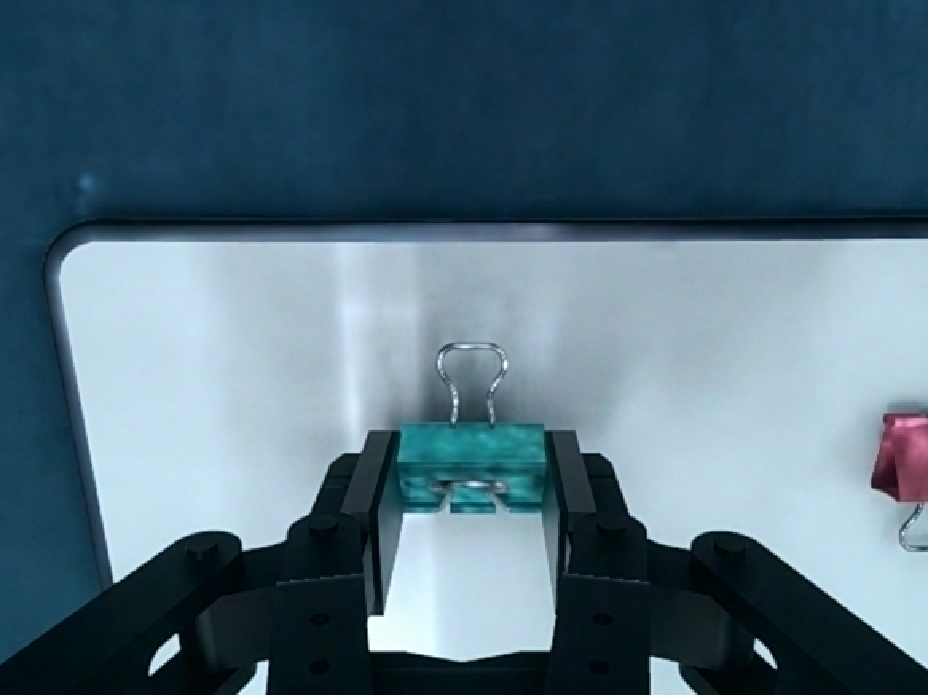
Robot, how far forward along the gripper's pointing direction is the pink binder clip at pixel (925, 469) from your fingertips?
1.2 centimetres

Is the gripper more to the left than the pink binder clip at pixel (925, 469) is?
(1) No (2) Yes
(2)

